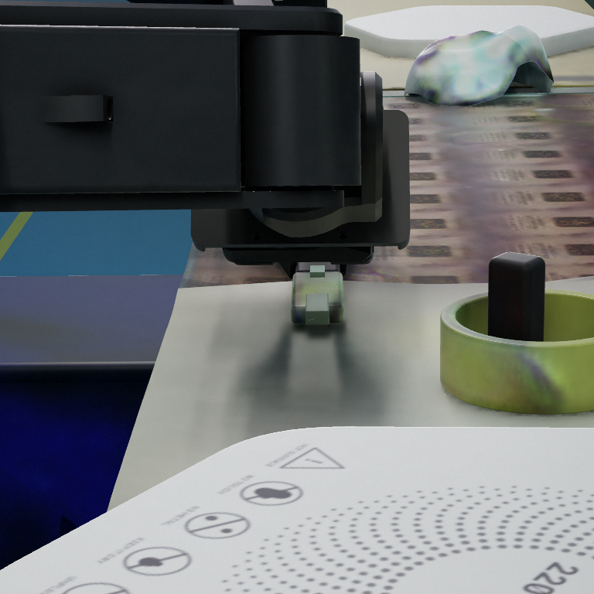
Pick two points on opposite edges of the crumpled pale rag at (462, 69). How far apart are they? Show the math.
True size ≈ 11.9 cm
Edges: (406, 78), (546, 57)
Apparent size = √((546 - 406)² + (78 - 57)²) = 142 px
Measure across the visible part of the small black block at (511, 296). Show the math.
True size ≈ 2.6 cm
Edges: (488, 296), (544, 297)
Apparent size = √((544 - 488)² + (297 - 296)²) = 56 px
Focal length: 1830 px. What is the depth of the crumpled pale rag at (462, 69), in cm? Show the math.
Distance = focal length × true size / apparent size = 1830 × 11.9 / 142 = 153.4 cm
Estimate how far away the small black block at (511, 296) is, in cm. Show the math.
Distance = focal length × true size / apparent size = 1830 × 2.6 / 56 = 85.0 cm
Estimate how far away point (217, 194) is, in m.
0.694
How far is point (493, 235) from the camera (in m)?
1.109
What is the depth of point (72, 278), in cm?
214.9
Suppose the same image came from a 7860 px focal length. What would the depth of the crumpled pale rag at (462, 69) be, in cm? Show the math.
Distance = focal length × true size / apparent size = 7860 × 11.9 / 142 = 658.7 cm
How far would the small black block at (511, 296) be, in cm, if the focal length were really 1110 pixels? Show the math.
Distance = focal length × true size / apparent size = 1110 × 2.6 / 56 = 51.5 cm
